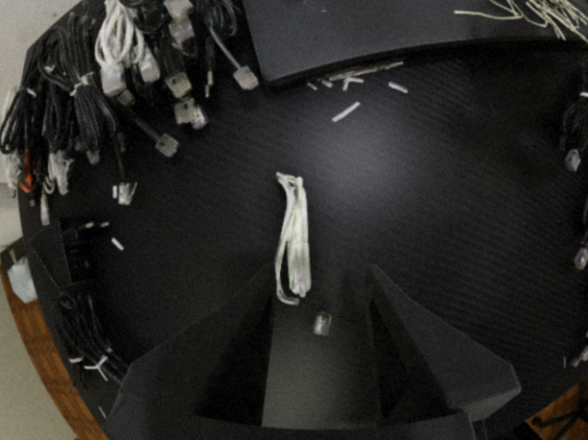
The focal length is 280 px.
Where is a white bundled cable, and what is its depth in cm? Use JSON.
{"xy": [295, 230], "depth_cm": 14.5}
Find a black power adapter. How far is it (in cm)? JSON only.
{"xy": [56, 257], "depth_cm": 14.0}
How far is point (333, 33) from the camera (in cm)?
15.1
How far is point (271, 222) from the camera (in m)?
0.17
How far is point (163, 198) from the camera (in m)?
0.17
